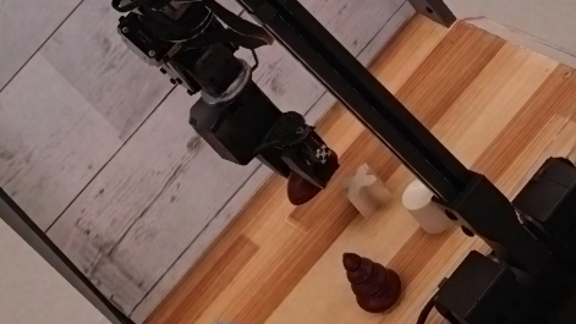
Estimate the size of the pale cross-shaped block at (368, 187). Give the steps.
True size ~ 2.7 cm
Endpoints: (351, 202), (380, 179)
Size in the image = sqrt((380 - 351)**2 + (202 - 179)**2) = 37 px
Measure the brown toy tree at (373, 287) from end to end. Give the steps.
True size ~ 4.0 cm
Endpoints: (346, 273), (397, 299)
Size in the image = sqrt((397 - 346)**2 + (299 - 273)**2) = 57 px
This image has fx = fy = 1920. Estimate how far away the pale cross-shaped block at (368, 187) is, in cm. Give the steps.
Distance = focal length * true size / size in the image = 1920 * 2.7 / 37 = 140.1 cm
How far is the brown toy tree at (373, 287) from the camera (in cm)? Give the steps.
Distance = focal length * true size / size in the image = 1920 * 4.0 / 57 = 134.7 cm
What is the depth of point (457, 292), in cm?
105.6
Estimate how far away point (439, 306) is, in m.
1.06
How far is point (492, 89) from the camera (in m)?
1.40
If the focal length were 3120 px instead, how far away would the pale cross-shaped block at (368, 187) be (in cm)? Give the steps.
Distance = focal length * true size / size in the image = 3120 * 2.7 / 37 = 227.7 cm
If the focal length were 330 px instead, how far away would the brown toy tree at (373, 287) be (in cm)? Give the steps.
Distance = focal length * true size / size in the image = 330 * 4.0 / 57 = 23.2 cm
